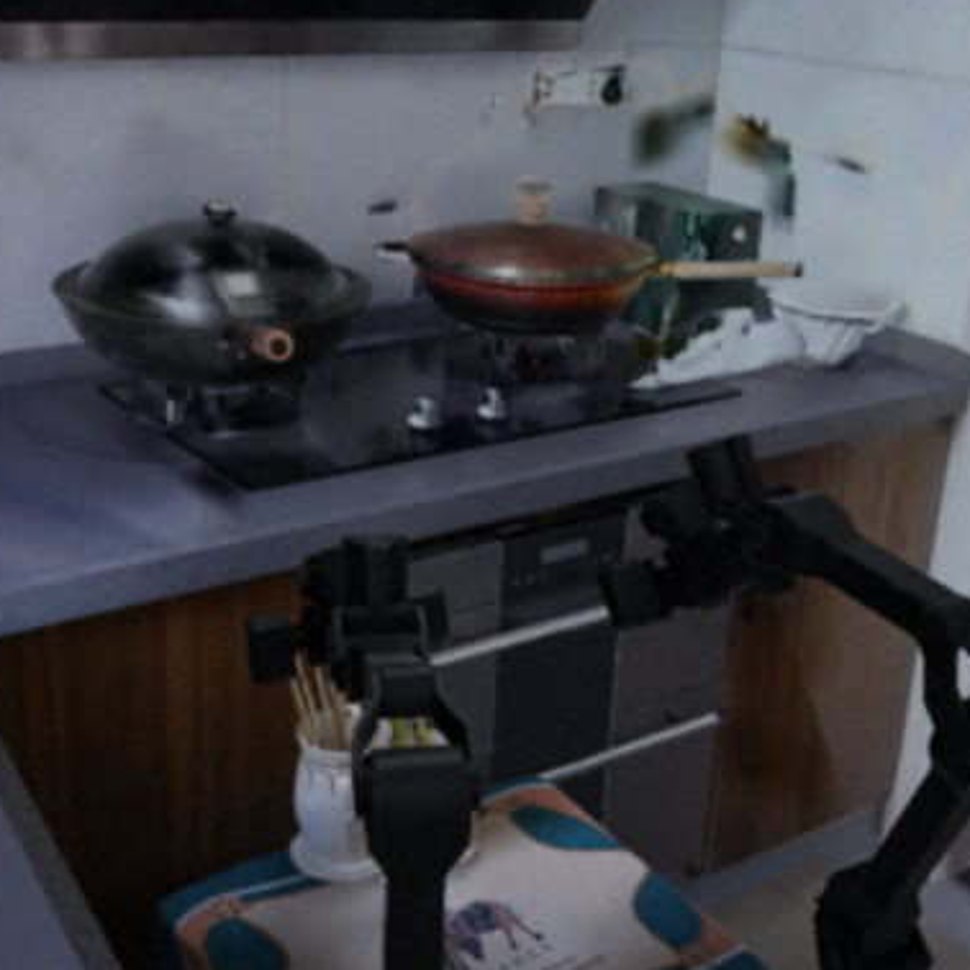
Query: What does the wok near 270,283 measure across?
Result: 0.29 m
Query: between the wok near 270,283 and the bowl near 822,324 which is further from camera
Result: the bowl
